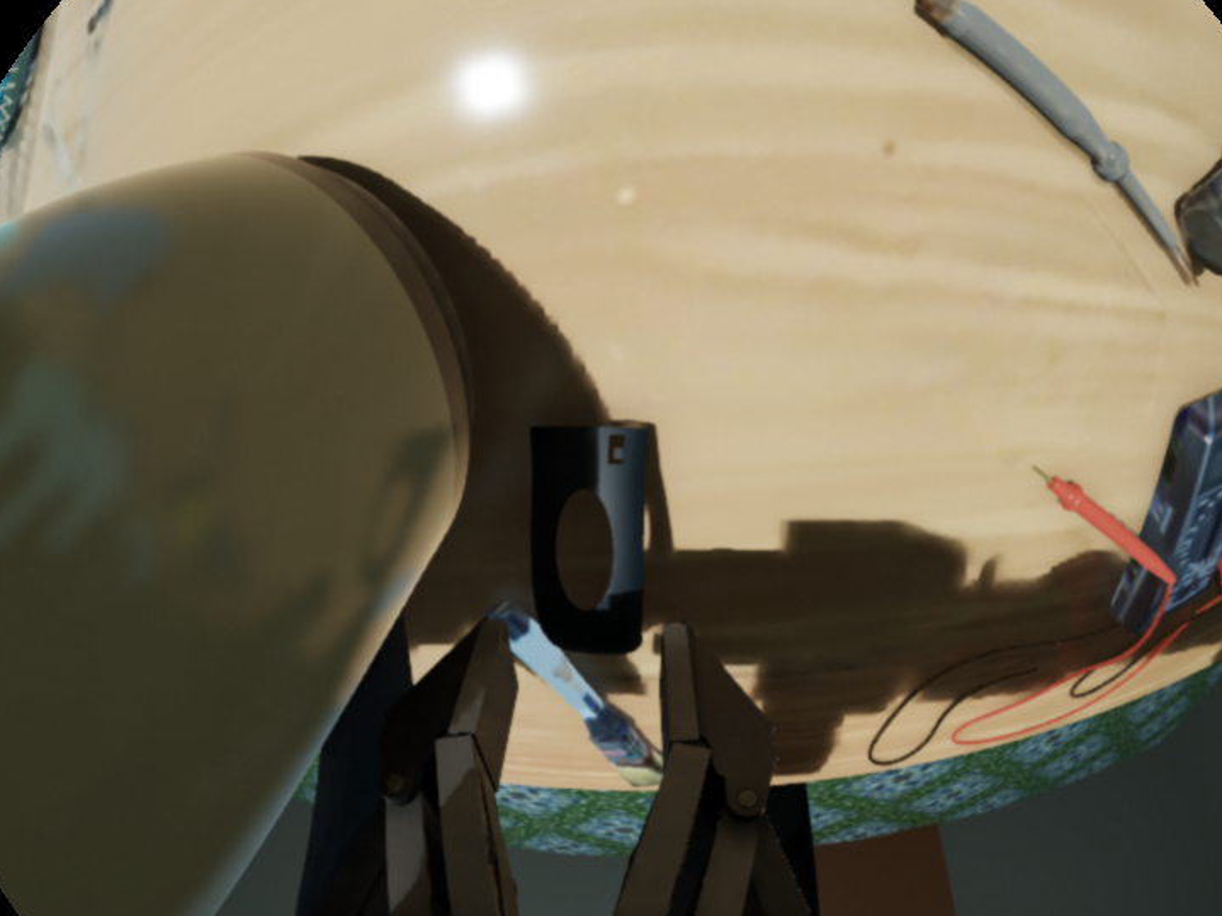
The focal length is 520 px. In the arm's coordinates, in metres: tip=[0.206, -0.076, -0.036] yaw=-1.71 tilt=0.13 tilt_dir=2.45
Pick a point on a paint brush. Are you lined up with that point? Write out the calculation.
Paint brush: pixel (548, 665)
Where the gripper would land: (592, 615)
Offset right in the image ~ -0.025 m
Offset up in the image ~ -0.059 m
Image right, in the arm's axes = (cos(yaw), sin(yaw)) = (cos(-1.71), sin(-1.71)) = (-0.139, -0.990)
Image up, in the arm's axes = (-sin(yaw), cos(yaw)) = (0.990, -0.139)
Move = offset right * image right + offset up * image up = -0.025 * (-0.139, -0.990) + (-0.059) * (0.990, -0.139) = (-0.055, 0.033) m
Goal = tip + move = (0.206, -0.076) + (-0.055, 0.033) = (0.151, -0.043) m
Distance to move = sqrt((-0.055)**2 + 0.033**2) = 0.064 m
Lined up (within 0.02 m)? 0.064 >= 0.02, so no
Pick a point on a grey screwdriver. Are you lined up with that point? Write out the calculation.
Grey screwdriver: pixel (939, 4)
Where the gripper would land: (592, 615)
Offset right in the image ~ 0.082 m
Offset up in the image ~ 0.172 m
Image right, in the arm's axes = (cos(yaw), sin(yaw)) = (cos(-1.71), sin(-1.71)) = (-0.139, -0.990)
Image up, in the arm's axes = (-sin(yaw), cos(yaw)) = (0.990, -0.139)
Move = offset right * image right + offset up * image up = 0.082 * (-0.139, -0.990) + 0.172 * (0.990, -0.139) = (0.159, -0.105) m
Goal = tip + move = (0.206, -0.076) + (0.159, -0.105) = (0.365, -0.181) m
Distance to move = sqrt(0.159**2 + (-0.105)**2) = 0.191 m
Lined up (within 0.02 m)? 0.191 >= 0.02, so no
